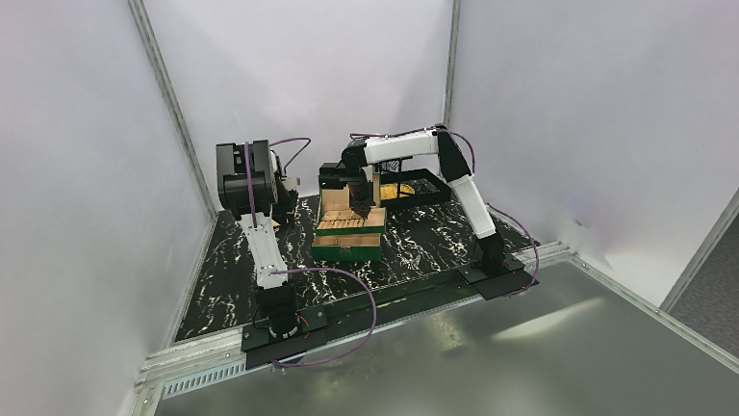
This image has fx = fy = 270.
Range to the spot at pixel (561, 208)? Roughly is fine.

92 cm.

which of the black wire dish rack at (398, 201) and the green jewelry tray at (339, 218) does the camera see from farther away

The black wire dish rack.

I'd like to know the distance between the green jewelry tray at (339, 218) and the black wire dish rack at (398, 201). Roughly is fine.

31 cm.

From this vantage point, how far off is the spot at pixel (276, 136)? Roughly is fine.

123 cm.

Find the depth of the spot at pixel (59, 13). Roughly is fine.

57 cm.

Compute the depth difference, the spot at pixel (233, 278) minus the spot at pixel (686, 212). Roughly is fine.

23 cm.

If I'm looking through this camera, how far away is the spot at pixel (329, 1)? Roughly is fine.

107 cm.

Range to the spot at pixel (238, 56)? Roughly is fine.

106 cm.

